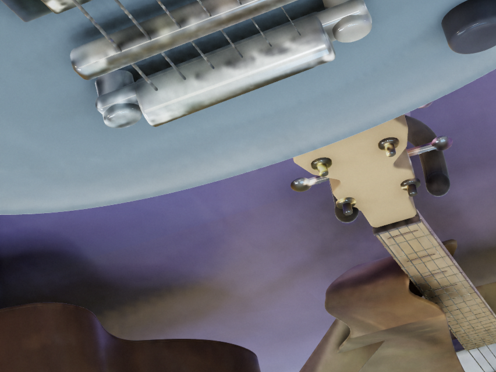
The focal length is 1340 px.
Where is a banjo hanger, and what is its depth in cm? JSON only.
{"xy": [436, 182], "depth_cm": 85.4}
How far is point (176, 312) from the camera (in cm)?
139.5
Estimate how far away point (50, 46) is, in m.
0.42
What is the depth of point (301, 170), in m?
1.07
